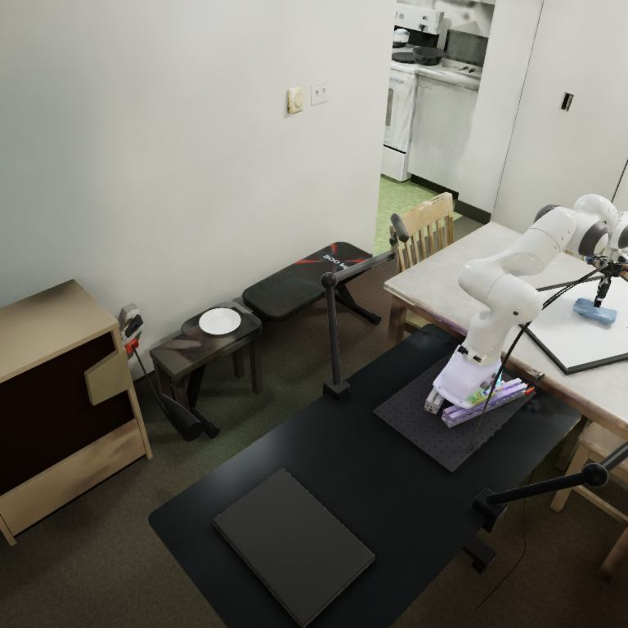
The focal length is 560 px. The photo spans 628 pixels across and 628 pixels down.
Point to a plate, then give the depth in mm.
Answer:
(220,322), 2549 mm

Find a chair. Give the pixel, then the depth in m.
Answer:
[426,213], 2.507 m

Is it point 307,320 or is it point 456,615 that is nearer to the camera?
point 456,615

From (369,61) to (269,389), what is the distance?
1.721 metres

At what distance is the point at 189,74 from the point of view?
2.158 meters

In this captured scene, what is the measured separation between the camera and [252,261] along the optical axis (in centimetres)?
288.9

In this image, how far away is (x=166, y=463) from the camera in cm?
247.0

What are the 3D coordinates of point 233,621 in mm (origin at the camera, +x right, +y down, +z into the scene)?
(-182, 695, 1263)

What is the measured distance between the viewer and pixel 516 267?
1.579 m

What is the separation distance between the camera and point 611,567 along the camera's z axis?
2031 millimetres

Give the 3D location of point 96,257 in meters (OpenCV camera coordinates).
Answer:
(-0.877, -0.225, 2.250)

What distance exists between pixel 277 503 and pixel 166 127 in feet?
4.946

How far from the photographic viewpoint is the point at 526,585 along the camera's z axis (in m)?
2.070

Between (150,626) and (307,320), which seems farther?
(307,320)

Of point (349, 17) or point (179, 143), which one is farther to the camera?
point (349, 17)

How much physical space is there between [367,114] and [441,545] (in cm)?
227.2

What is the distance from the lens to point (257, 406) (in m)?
2.735

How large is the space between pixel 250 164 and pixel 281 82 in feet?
1.251

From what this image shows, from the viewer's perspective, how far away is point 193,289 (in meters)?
2.695

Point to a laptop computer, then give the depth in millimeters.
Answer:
[319, 565], 1344 millimeters

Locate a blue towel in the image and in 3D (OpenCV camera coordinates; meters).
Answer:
[602, 313], at (1.067, -0.002, 2.069)
